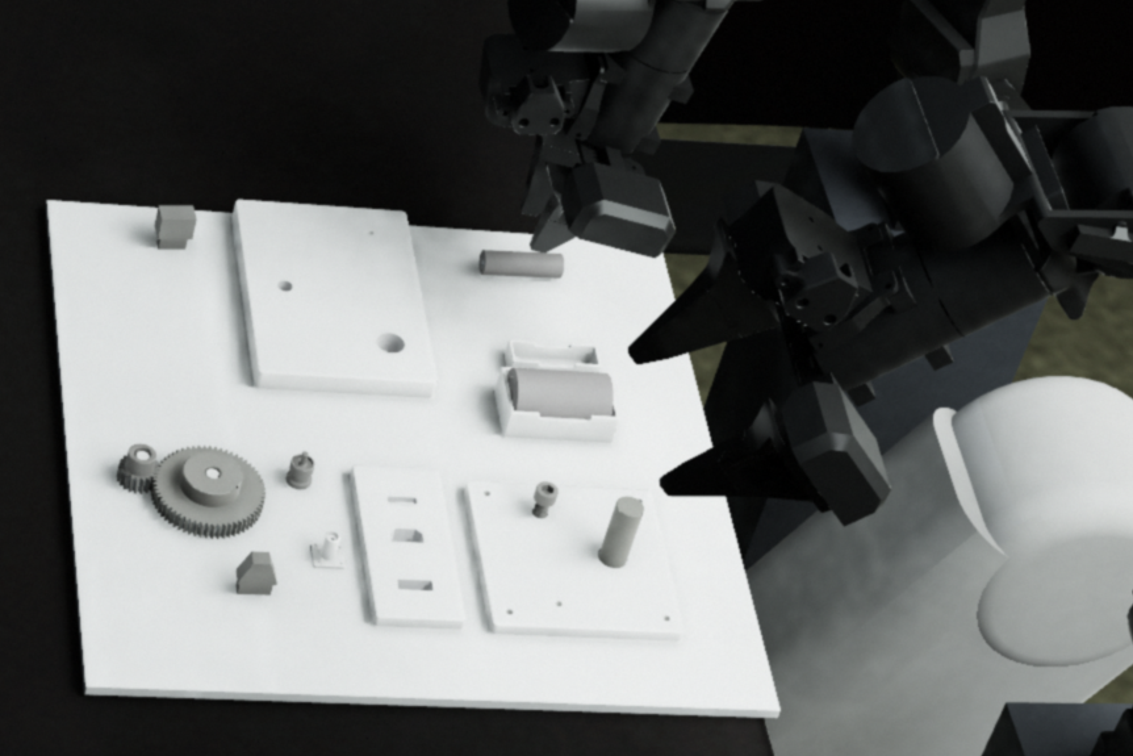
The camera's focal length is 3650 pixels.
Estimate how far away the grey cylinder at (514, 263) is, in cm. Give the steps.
True size ≈ 5.2 cm
Edges: (478, 262), (563, 266)
Size in pixels = sqrt((563 - 478)^2 + (266 - 262)^2) = 85 px
Distance = focal length * true size / size in pixels = 3650 * 5.2 / 85 = 223.3 cm
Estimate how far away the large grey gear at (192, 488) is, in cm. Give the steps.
True size ≈ 6.2 cm
Edges: (152, 478), (262, 506)
Size in pixels = sqrt((262 - 152)^2 + (506 - 478)^2) = 114 px
Distance = focal length * true size / size in pixels = 3650 * 6.2 / 114 = 198.5 cm
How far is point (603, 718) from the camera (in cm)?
197.9
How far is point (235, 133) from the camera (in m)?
2.274
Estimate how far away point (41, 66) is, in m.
2.279
